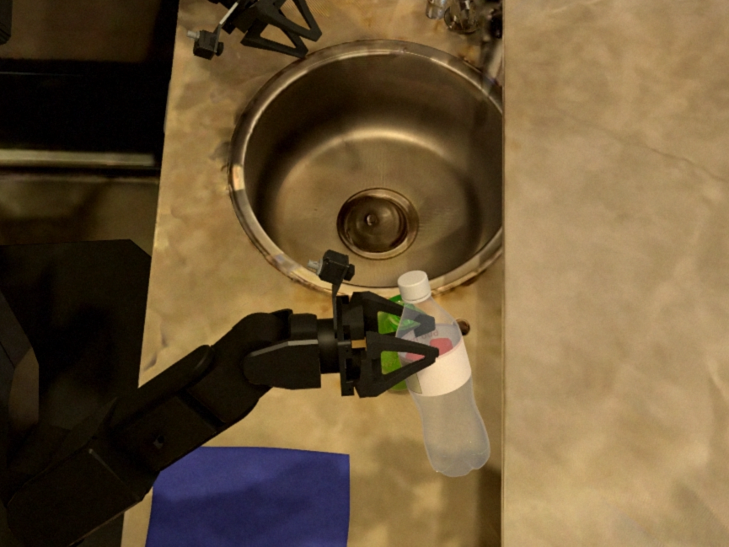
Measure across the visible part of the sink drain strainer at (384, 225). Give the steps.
True size ~ 8.2 cm
Endpoints: (347, 225), (407, 225)
Size in the image = 407 - 347 = 60 px
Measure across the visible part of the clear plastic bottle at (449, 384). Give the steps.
True size ~ 6.4 cm
Endpoints: (411, 395), (471, 379)
Size in the image = sqrt((471 - 411)**2 + (395 - 379)**2) = 62 px
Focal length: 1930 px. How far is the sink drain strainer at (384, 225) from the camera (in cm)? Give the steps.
Distance from the camera = focal length * true size / size in the image = 1930 * 8.2 / 60 = 263.8 cm
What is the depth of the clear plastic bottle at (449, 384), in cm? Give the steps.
Distance from the camera = focal length * true size / size in the image = 1930 * 6.4 / 62 = 199.2 cm
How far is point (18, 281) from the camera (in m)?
3.084
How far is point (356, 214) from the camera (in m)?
2.665
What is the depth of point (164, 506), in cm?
228.1
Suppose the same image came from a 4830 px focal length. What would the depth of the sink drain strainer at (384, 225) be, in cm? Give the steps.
Distance from the camera = focal length * true size / size in the image = 4830 * 8.2 / 60 = 660.1 cm
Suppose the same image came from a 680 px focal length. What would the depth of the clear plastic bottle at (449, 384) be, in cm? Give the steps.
Distance from the camera = focal length * true size / size in the image = 680 * 6.4 / 62 = 70.2 cm
